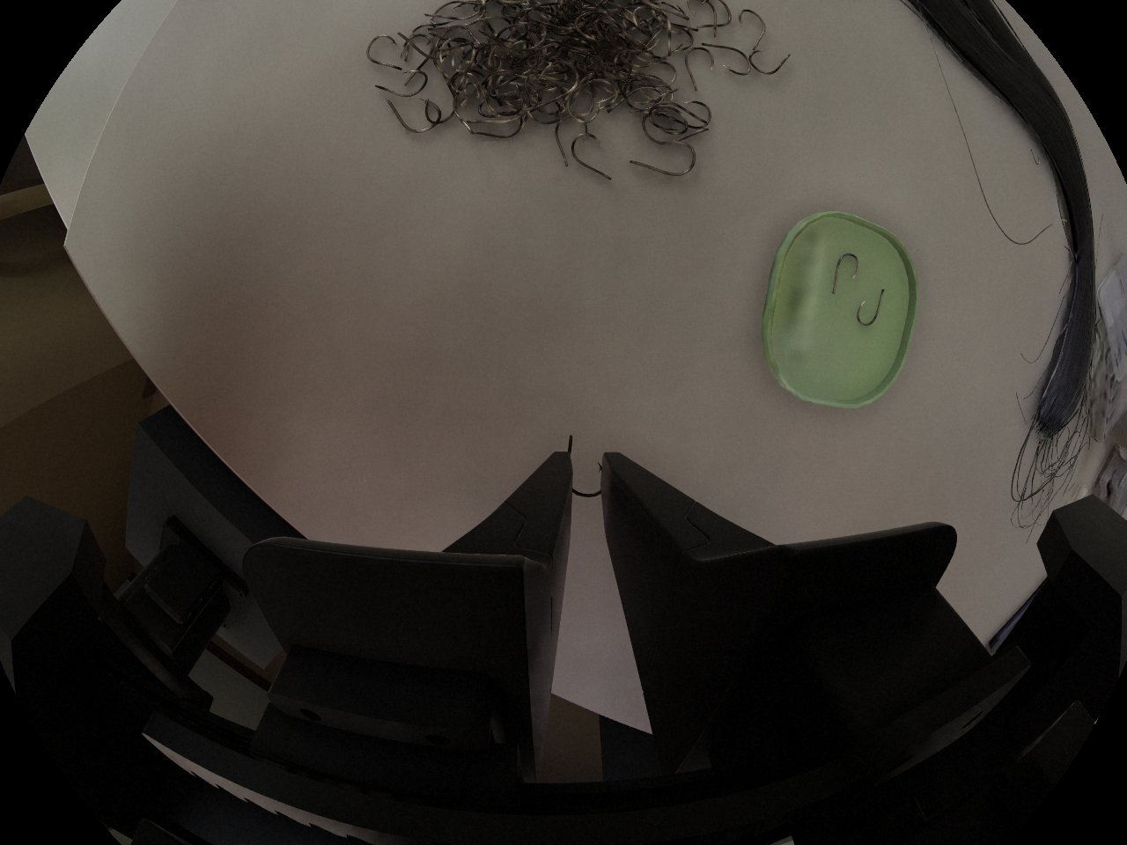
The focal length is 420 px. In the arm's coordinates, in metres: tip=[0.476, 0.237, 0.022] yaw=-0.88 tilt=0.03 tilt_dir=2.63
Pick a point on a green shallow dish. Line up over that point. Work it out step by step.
Green shallow dish: at (829, 357)
Spot straight below the gripper: (577, 421)
Offset right in the image ≈ 0.087 m
Offset up in the image ≈ 0.028 m
Image right, in the arm's axes = (cos(yaw), sin(yaw)) = (cos(-0.88), sin(-0.88)) = (0.637, -0.771)
Image up, in the arm's axes = (-sin(yaw), cos(yaw)) = (0.771, 0.637)
Move = offset right · image right + offset up · image up = 0.087 · (0.637, -0.771) + 0.028 · (0.771, 0.637) = (0.077, -0.049) m
Goal = tip + move = (0.476, 0.237) + (0.077, -0.049) = (0.553, 0.188) m
Length of the move = √(0.077² + (-0.049)²) = 0.091 m
Lined up before the move (within 0.02 m)? 0.091 ≥ 0.02, so no
